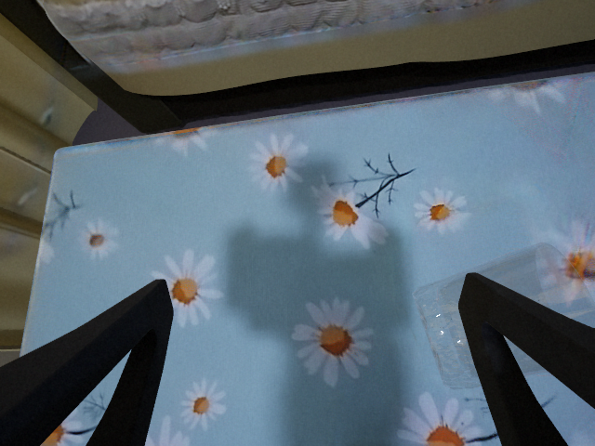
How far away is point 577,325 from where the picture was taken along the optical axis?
3.06 inches

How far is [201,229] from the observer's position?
351 millimetres

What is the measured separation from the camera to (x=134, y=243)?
36.2cm

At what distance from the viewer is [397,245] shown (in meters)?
0.312

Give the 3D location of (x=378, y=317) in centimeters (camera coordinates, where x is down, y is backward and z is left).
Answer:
(7.3, -29.9, -6.3)

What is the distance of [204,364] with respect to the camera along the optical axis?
316 mm

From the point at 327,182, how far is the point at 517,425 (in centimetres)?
26.3

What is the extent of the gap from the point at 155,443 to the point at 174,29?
590 millimetres

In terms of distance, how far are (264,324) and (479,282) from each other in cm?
23.3

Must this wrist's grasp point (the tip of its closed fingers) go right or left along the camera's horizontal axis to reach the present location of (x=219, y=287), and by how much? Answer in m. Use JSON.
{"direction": "left", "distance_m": 0.072}

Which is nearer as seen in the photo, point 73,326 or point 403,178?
point 403,178

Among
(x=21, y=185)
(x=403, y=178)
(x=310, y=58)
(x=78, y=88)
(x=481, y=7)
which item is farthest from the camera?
(x=78, y=88)

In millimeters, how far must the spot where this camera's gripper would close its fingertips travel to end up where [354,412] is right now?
207

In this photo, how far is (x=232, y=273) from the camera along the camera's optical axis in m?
0.334

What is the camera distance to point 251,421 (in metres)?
0.297

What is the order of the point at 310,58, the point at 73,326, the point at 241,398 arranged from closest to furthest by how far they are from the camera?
the point at 241,398 < the point at 73,326 < the point at 310,58

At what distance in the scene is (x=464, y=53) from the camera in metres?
0.670

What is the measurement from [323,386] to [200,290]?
0.131 meters

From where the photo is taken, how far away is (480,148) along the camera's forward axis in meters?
0.320

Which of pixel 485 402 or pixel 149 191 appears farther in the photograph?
pixel 149 191

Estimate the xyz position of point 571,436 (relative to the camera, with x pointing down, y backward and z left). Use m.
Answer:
(0.141, -0.255, -0.181)

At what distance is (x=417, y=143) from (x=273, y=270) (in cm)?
16.5

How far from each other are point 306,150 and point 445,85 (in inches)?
26.91

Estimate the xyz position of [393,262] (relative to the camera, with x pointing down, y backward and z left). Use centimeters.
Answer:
(3.2, -30.9, -7.7)

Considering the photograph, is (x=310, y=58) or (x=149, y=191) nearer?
(x=149, y=191)

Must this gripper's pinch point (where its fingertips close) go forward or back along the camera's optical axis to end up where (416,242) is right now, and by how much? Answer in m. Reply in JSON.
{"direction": "forward", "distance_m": 0.191}

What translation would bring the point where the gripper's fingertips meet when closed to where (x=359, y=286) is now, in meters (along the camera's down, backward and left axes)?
(0.030, -0.191, -0.044)
